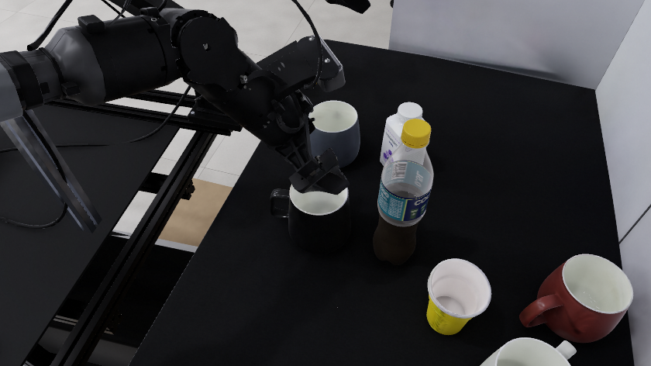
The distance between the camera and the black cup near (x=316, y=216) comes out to 59.8 cm.
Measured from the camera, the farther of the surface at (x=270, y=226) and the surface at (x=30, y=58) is the surface at (x=270, y=226).
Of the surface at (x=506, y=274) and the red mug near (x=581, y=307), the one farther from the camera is the surface at (x=506, y=274).
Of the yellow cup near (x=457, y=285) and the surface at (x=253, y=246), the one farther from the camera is the surface at (x=253, y=246).
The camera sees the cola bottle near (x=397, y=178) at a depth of 51.3 cm.
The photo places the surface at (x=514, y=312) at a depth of 60.0 cm.
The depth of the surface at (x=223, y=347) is 57.1 cm.
